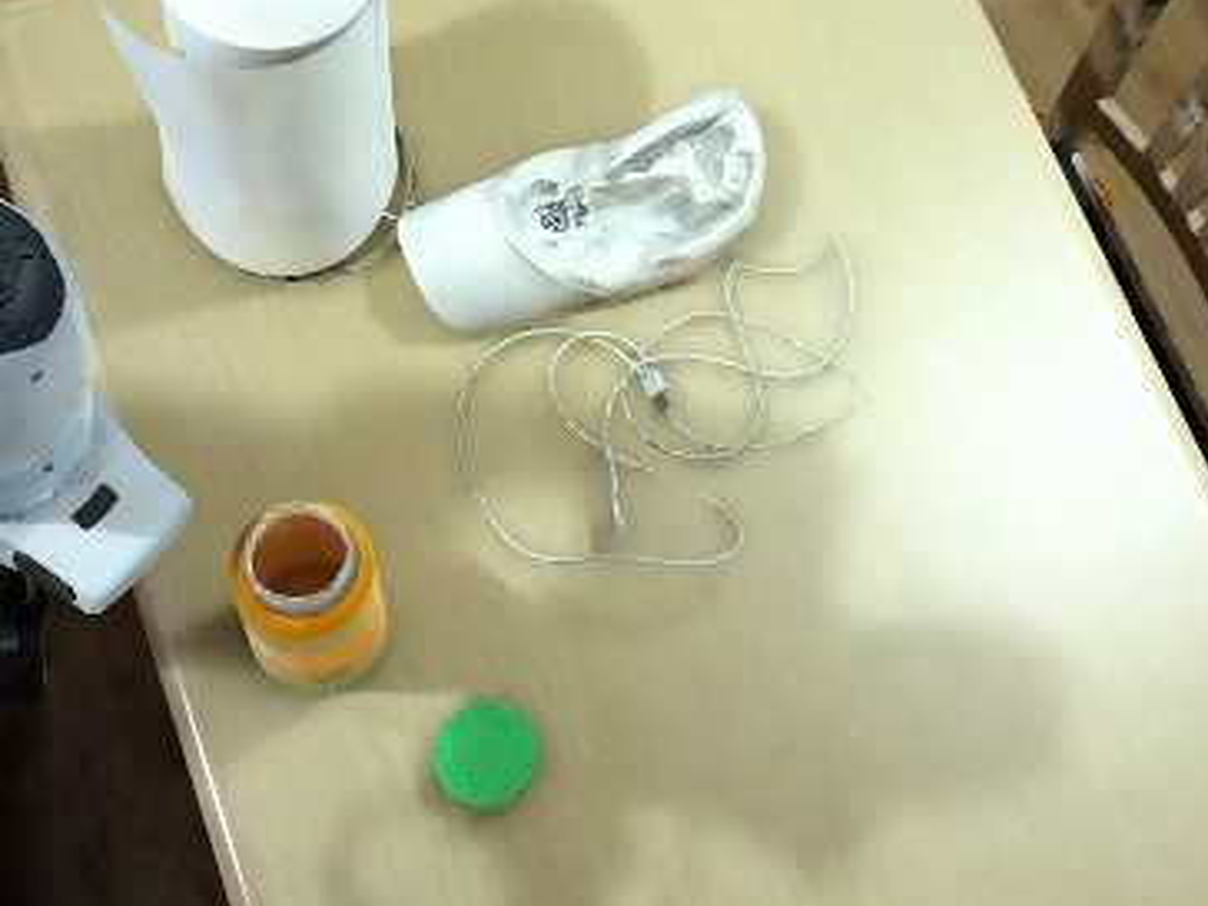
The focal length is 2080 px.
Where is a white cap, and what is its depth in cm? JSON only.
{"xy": [599, 233], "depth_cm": 153.4}
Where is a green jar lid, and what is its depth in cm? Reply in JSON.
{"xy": [502, 768], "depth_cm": 139.4}
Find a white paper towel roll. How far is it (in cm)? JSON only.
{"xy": [283, 117], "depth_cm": 132.8}
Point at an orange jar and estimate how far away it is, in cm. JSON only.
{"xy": [306, 579], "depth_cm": 144.0}
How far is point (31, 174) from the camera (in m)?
1.527
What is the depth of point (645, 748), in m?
1.433
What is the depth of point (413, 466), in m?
1.485
